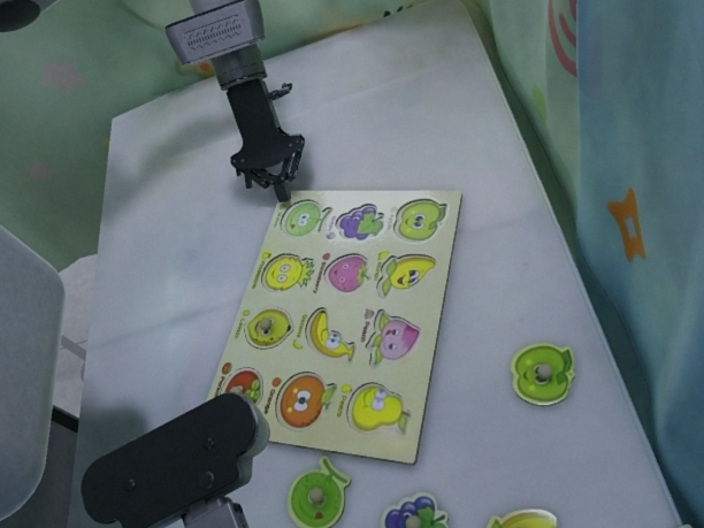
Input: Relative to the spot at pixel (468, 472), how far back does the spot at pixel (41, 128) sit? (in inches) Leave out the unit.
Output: 17.2
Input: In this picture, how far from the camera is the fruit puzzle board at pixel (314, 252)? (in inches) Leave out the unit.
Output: 27.7
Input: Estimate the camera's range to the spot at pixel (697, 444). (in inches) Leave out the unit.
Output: 15.4
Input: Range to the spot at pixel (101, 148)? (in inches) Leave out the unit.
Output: 40.2
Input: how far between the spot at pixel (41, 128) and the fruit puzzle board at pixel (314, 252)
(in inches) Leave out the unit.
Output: 21.7
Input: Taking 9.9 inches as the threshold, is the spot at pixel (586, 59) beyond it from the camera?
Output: yes
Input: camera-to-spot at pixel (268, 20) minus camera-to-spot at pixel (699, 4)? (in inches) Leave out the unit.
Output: 23.7
